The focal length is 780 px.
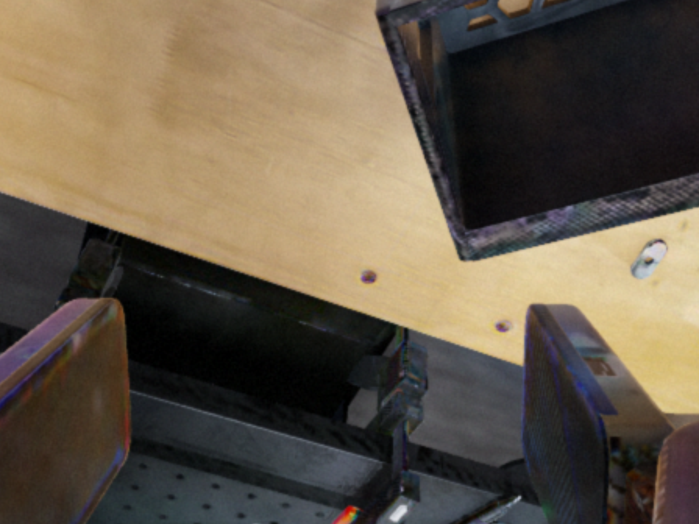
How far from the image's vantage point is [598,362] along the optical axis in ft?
0.251

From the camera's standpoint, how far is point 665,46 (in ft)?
0.865

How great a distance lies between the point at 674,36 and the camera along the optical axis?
0.267m

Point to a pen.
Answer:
(473,523)

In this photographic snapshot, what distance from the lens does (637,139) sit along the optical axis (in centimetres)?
22.6

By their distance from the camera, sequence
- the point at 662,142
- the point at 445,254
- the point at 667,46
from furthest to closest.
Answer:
the point at 445,254 → the point at 667,46 → the point at 662,142

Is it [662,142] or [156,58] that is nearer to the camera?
[662,142]

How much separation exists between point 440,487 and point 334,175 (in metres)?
0.275

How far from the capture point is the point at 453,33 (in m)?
0.316

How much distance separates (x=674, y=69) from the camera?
0.819 ft

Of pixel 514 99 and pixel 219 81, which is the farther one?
pixel 219 81

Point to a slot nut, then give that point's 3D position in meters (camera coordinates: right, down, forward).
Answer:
(646,270), at (0.150, 0.004, 0.388)

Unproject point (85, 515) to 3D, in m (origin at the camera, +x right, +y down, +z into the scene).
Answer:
(-0.030, 0.028, 0.089)

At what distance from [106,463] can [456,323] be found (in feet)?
1.109

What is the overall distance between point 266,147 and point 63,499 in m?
0.291

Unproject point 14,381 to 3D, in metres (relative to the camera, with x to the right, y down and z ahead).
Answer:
(-0.031, 0.011, 0.072)

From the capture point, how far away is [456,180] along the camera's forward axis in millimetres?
232

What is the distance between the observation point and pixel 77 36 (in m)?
0.335
